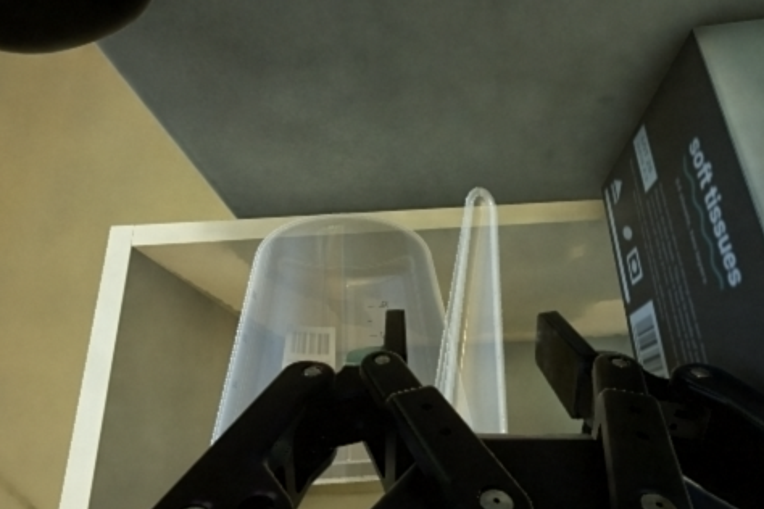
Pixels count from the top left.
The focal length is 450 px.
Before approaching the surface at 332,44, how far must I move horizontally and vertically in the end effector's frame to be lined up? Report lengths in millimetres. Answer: Aligning the claw with the surface at 332,44 in the gripper's frame takes 47 millimetres to the left and 100 millimetres up.
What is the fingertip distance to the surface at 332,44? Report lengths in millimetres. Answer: The surface at 332,44 sits 111 millimetres from the gripper's fingertips.
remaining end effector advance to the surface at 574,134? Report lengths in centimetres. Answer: Looking down the gripper's axis, the fingertips are behind the surface at 574,134 by 4.8 centimetres.
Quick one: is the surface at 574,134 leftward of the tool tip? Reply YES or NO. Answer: NO
